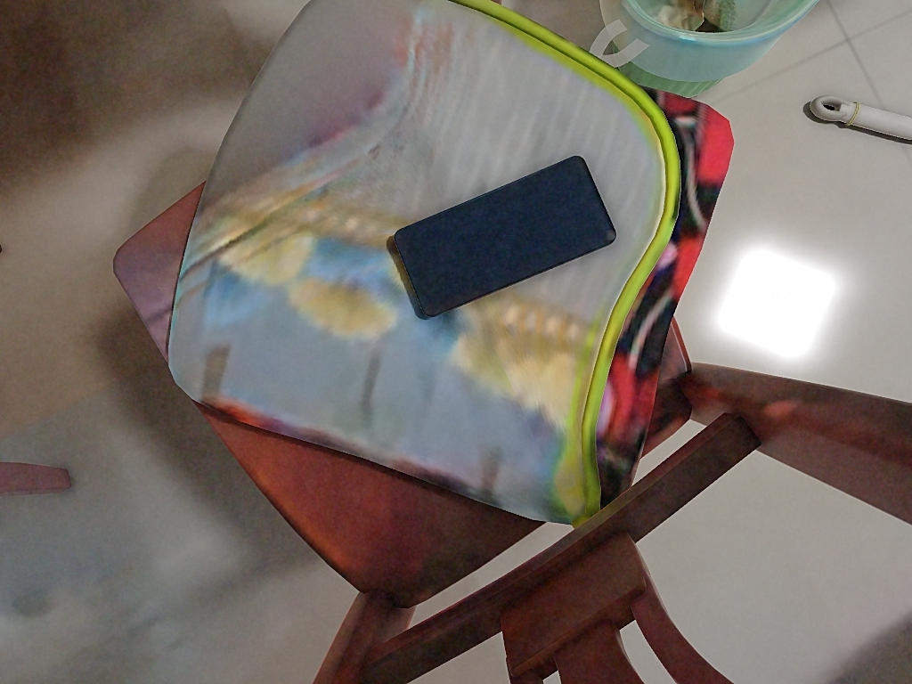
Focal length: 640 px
The physical length of the black phone comes to roughly 154 millimetres.
For the black phone, the width is 72 millimetres.
The distance from the camera to the black phone comes out to 477 millimetres.
